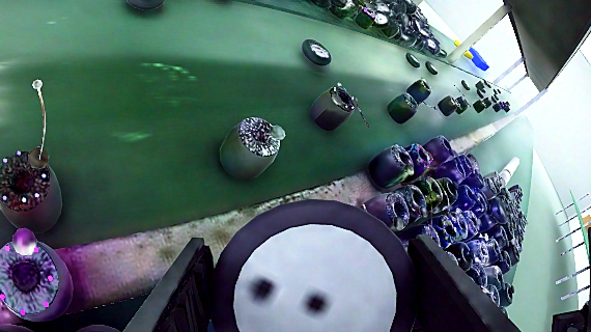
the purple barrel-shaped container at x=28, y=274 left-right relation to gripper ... left
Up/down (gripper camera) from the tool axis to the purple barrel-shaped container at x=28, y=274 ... down
